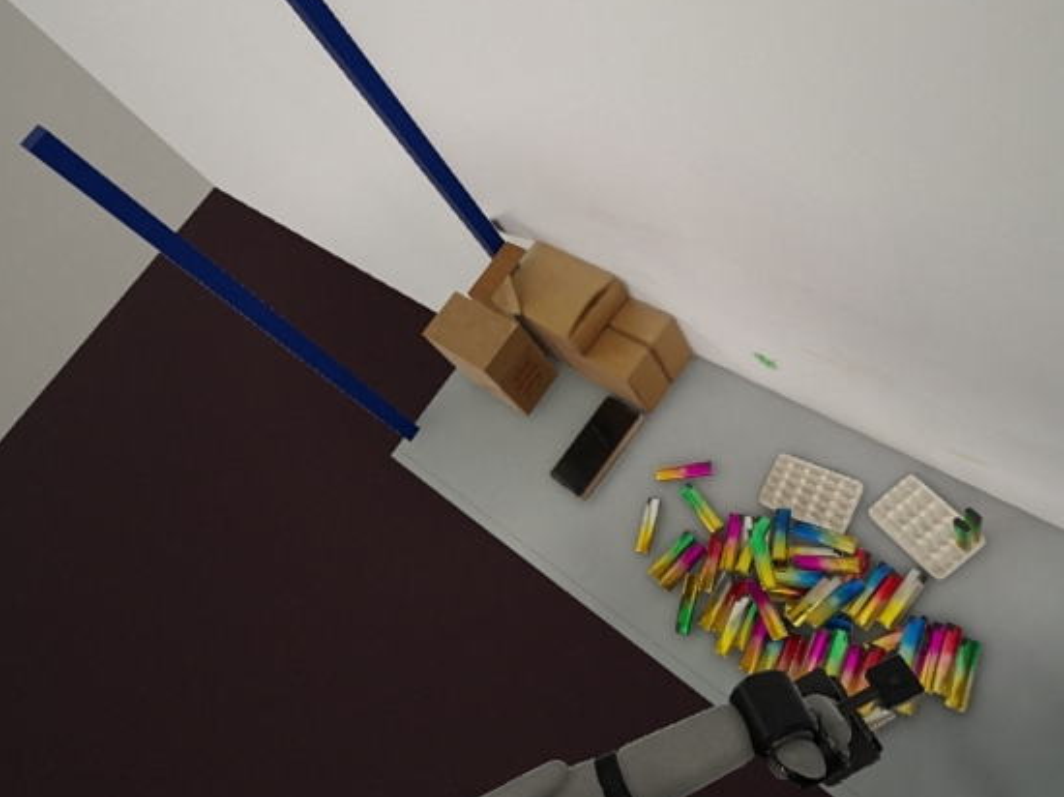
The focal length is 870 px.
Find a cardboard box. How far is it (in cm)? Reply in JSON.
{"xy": [569, 287], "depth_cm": 131.0}
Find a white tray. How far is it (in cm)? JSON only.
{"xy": [825, 486], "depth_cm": 117.3}
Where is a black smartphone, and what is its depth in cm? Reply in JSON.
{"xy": [587, 463], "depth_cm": 134.0}
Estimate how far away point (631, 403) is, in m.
1.36
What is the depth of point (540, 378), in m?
1.43
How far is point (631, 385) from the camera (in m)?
1.27
